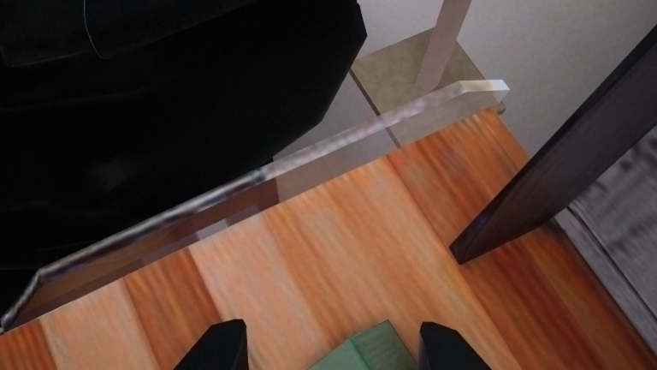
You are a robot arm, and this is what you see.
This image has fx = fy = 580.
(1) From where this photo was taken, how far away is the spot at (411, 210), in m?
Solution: 0.245 m
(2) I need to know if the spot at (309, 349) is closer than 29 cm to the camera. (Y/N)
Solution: Y
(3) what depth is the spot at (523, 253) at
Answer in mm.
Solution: 239 mm
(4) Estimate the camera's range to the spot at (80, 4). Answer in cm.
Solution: 28.2 cm
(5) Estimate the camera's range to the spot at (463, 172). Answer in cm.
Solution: 25.3 cm
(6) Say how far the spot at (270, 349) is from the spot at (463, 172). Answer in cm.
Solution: 11.0 cm
